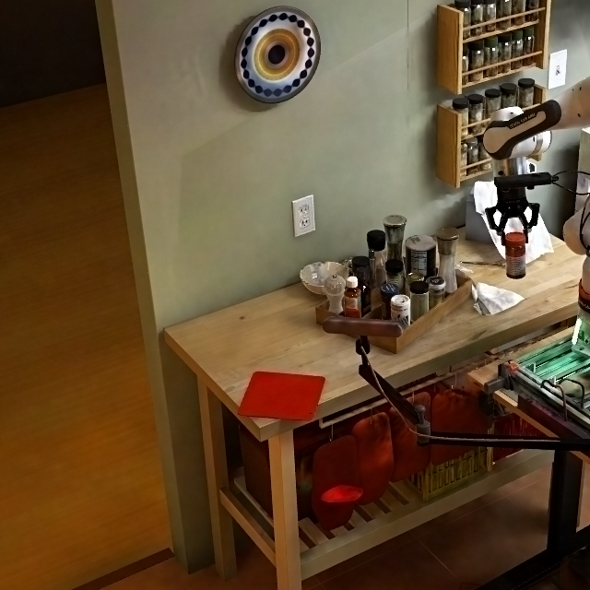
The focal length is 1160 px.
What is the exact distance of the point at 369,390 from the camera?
288.7 centimetres

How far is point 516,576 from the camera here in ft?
11.172

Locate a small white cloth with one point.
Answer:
(500,300)

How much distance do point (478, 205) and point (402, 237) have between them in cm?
31.7

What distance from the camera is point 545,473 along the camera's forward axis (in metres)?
3.945

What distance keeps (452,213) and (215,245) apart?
0.814 meters

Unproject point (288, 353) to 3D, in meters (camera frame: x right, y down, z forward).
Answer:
(-0.018, 0.152, 3.011)

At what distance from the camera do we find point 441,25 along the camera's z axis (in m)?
3.182

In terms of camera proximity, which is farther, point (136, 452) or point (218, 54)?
point (136, 452)

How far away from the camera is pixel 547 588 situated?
3.489m

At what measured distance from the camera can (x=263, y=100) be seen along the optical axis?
2.972 m

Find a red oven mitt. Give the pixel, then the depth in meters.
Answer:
[333,506], 3.018 meters

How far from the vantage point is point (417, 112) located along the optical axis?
329.5 cm

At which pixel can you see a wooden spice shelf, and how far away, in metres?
(451, 143), 3.315 metres

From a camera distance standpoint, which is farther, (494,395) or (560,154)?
(560,154)

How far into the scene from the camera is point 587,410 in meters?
2.755

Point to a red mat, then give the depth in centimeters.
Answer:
(297,395), 284.4 centimeters

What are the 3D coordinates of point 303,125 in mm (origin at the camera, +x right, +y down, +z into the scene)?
(24, -454, 3112)

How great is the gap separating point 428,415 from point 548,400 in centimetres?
39.2

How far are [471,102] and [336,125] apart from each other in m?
0.417

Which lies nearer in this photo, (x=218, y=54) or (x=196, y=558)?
(x=218, y=54)
